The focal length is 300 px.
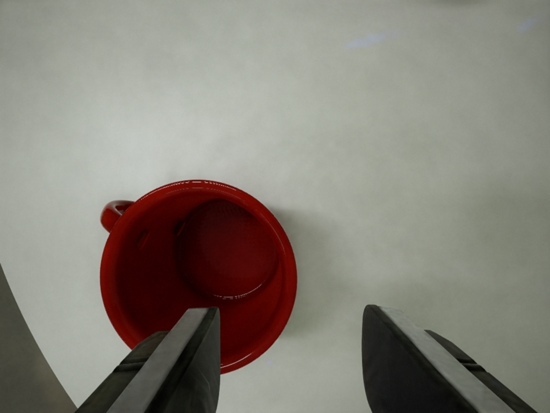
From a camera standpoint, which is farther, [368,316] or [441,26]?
[441,26]

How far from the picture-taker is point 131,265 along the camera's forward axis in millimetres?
155

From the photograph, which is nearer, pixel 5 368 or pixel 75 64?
pixel 75 64

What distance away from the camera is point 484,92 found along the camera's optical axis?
21.3 centimetres

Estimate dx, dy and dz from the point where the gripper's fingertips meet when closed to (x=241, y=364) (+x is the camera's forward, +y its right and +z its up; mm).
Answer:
(68, -19, -40)

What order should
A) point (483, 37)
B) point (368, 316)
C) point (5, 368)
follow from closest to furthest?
point (368, 316) < point (483, 37) < point (5, 368)

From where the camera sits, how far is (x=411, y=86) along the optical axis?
21.4cm

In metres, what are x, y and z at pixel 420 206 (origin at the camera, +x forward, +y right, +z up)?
(0.217, 0.105, 0.000)

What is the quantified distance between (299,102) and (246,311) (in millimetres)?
148

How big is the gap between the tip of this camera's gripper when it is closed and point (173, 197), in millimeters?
94

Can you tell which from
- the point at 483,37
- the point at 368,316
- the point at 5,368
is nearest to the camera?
the point at 368,316

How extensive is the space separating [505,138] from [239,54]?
0.199 metres

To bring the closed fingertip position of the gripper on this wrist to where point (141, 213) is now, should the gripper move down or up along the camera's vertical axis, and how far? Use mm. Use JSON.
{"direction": "up", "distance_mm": 30}

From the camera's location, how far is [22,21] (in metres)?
0.219

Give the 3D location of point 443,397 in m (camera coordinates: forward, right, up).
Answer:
(0.036, 0.020, -0.023)

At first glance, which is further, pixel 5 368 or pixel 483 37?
pixel 5 368

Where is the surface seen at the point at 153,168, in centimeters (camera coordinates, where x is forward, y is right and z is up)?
(22.0, -8.9, 2.8)

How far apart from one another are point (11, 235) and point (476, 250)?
34.2cm

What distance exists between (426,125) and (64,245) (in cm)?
27.9

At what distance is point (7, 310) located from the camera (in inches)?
39.17

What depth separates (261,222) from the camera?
0.141 metres

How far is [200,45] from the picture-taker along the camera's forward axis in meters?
0.217

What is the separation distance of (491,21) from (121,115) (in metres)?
0.272

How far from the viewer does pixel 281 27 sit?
215 mm

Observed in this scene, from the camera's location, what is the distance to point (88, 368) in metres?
0.226

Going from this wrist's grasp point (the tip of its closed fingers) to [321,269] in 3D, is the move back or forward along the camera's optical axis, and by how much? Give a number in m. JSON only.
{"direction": "forward", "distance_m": 0.149}

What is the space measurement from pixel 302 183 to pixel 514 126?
0.156 meters
